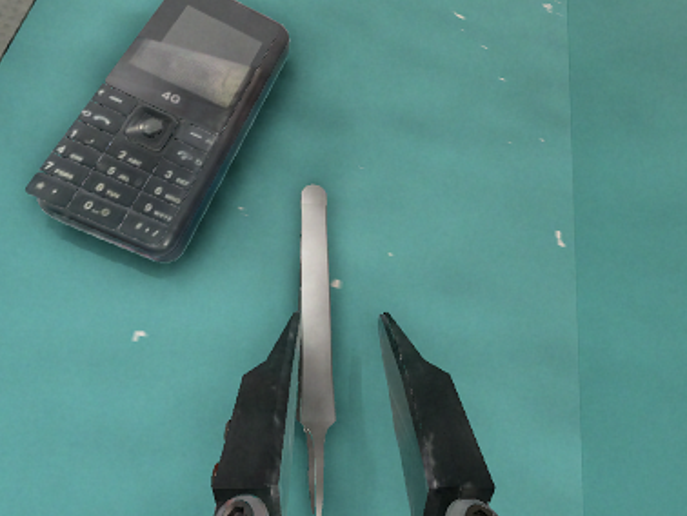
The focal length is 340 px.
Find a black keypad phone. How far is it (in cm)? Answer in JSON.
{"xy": [173, 151], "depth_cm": 13.7}
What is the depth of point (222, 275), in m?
0.144
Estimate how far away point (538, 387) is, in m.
0.161
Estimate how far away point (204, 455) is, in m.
0.127
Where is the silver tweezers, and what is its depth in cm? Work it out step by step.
Pixel: (317, 373)
Opposite edges: (316, 185), (316, 483)
Size in pixels = 483 − 185 = 298 px
True size ≈ 11.6 cm
Distance = focal length × true size ÷ size in pixels = 340 × 11.6 ÷ 298 = 13.2 cm
